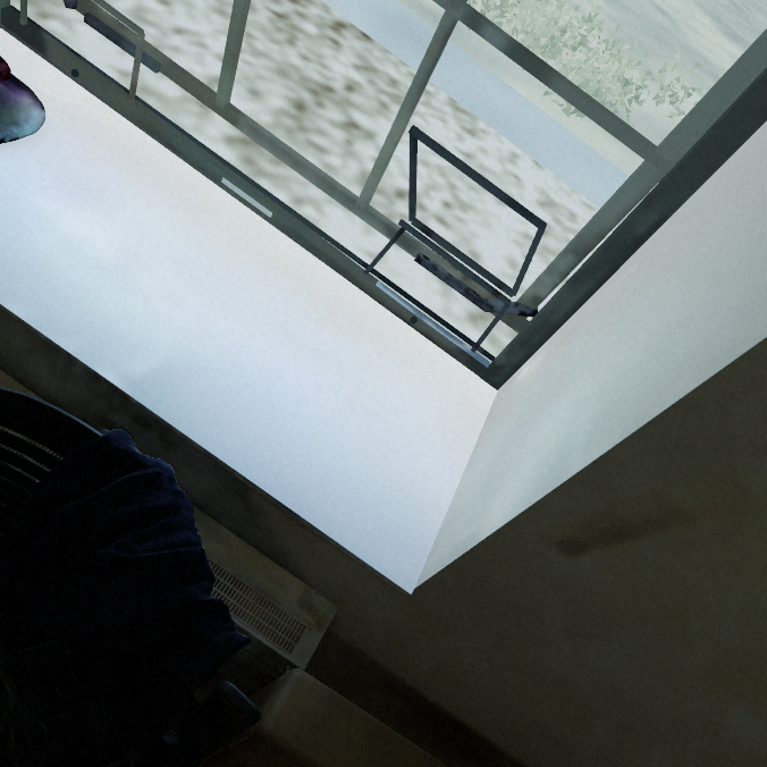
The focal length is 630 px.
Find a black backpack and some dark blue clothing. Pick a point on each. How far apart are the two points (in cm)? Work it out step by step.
Black backpack: pixel (84, 756), depth ≈ 65.3 cm
Dark blue clothing: pixel (89, 521), depth ≈ 68.2 cm
Difference in the image plane ≈ 23.8 cm
Depth difference = 68.2 − 65.3 = 2.9 cm
Total distance = √(difference in the image plane² + depth difference²) = √(23.8² + 2.9²) = 24.0 cm
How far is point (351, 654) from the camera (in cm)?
112.5
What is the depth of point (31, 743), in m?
0.65
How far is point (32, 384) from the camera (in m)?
1.00
